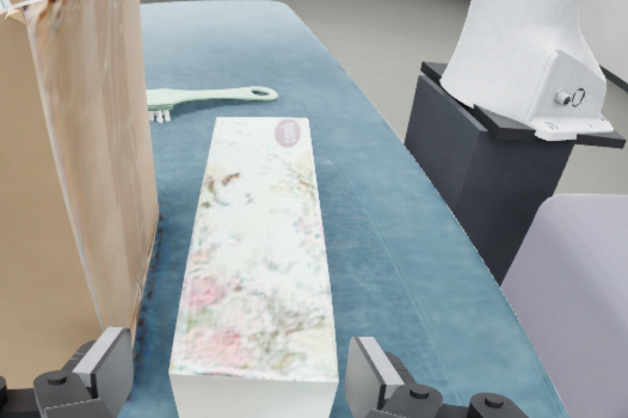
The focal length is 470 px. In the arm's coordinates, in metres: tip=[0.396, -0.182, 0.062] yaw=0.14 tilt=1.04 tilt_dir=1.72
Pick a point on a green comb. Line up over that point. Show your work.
Green comb: pixel (172, 98)
Going straight down, the gripper lands at: (239, 368)
Gap right in the picture ≈ -0.067 m
Gap up in the picture ≈ 0.277 m
Picture right, in the arm's axes = (cos(yaw), sin(yaw)) = (cos(0.14), sin(0.14)) = (0.990, 0.140)
Picture up, in the arm's axes = (-sin(yaw), cos(yaw)) = (-0.140, 0.990)
Move = gap right × picture right + gap up × picture up = -0.067 × (0.990, 0.140) + 0.277 × (-0.140, 0.990) = (-0.105, 0.265) m
New position = tip + move = (0.396, -0.182) + (-0.105, 0.265) = (0.291, 0.083) m
Length of the move = √((-0.105)² + 0.265²) = 0.285 m
Already lined up (within 0.02 m)? 0.285 ≥ 0.02, so no
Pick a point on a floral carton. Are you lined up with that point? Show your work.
Floral carton: pixel (254, 171)
Going straight down, the gripper lands at: (239, 368)
Gap right in the picture ≈ 0.004 m
Gap up in the picture ≈ 0.122 m
Picture right, in the arm's axes = (cos(yaw), sin(yaw)) = (cos(0.14), sin(0.14)) = (0.990, 0.140)
Picture up, in the arm's axes = (-sin(yaw), cos(yaw)) = (-0.140, 0.990)
Move = gap right × picture right + gap up × picture up = 0.004 × (0.990, 0.140) + 0.122 × (-0.140, 0.990) = (-0.013, 0.121) m
New position = tip + move = (0.396, -0.182) + (-0.013, 0.121) = (0.383, -0.061) m
Length of the move = √((-0.013)² + 0.121²) = 0.122 m
Lined up (within 0.02 m)? 0.122 ≥ 0.02, so no
